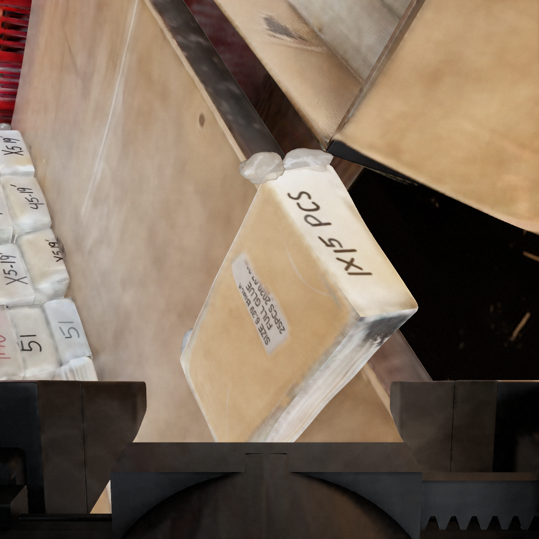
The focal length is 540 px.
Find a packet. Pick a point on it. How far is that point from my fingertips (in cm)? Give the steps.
Where the fingertips would meet: at (268, 392), depth: about 19.1 cm
Packet: at (60, 322), depth: about 64.5 cm
Ahead = object depth - fingertip depth = 64.5 - 19.1 = 45.4 cm
Right of the fingertips: about -24.9 cm
Down from the fingertips: about 2.0 cm
Distance = sqrt(ahead^2 + right^2 + down^2) = sqrt(45.4^2 + (-24.9)^2 + 2.0^2) = 51.8 cm
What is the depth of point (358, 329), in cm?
22.6
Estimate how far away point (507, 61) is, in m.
0.29
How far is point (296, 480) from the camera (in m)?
0.08
